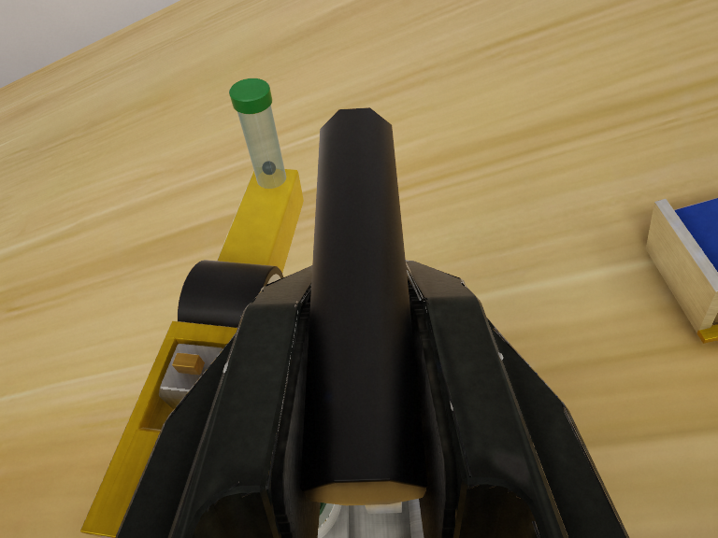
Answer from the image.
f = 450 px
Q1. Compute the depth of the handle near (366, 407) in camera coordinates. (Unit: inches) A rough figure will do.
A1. 2 inches

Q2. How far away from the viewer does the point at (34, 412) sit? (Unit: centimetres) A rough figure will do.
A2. 35 centimetres

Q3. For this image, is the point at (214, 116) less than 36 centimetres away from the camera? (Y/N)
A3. N

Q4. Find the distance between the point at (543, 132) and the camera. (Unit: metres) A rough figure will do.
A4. 0.32 metres

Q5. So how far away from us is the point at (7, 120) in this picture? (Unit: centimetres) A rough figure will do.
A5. 82 centimetres

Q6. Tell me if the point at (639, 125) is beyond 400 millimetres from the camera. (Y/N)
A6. N

